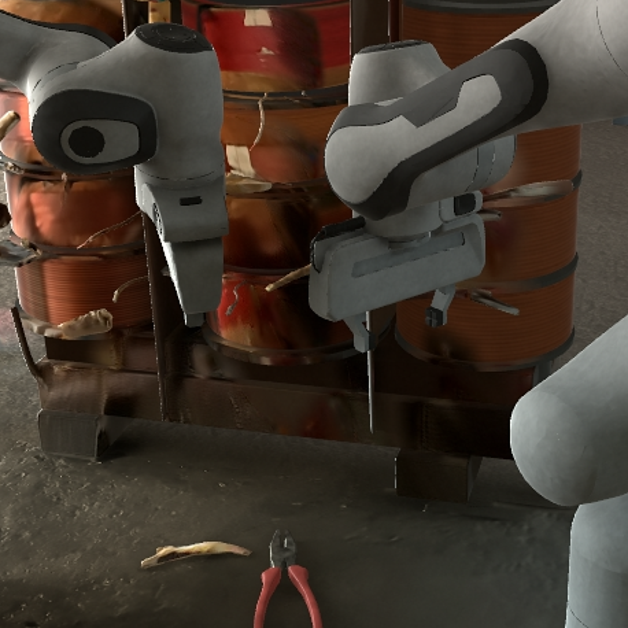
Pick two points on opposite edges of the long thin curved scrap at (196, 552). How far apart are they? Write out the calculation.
Physical span: about 10.6 cm
Endpoints: (148, 558), (241, 547)
Span in pixels = sqrt((241 - 148)^2 + (558 - 547)^2) = 94 px
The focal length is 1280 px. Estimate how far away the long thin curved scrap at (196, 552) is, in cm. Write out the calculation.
Distance = focal length * physical span / span in pixels = 1280 * 10.6 / 94 = 144.3 cm
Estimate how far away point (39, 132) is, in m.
1.158
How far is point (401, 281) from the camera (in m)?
1.254
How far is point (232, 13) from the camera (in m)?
1.419
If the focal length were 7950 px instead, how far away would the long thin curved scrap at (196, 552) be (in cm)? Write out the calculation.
Distance = focal length * physical span / span in pixels = 7950 * 10.6 / 94 = 896.5 cm
